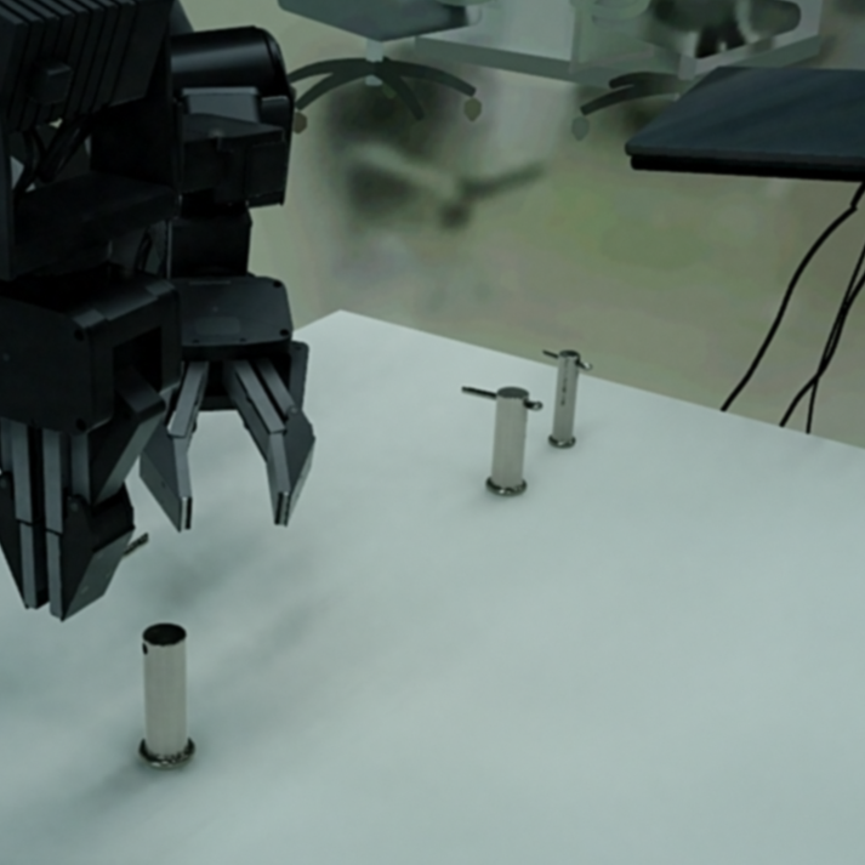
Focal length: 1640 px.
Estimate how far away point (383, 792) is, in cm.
73.3
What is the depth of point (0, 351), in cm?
59.3
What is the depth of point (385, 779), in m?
0.742
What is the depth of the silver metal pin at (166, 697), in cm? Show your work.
True span ≈ 6.7 cm
Edge pixels: (166, 623), (166, 770)
Span in pixels = 770 − 623 = 147 px
Distance from the camera = focal length × true span ÷ span in pixels = 1640 × 6.7 ÷ 147 = 74.7 cm
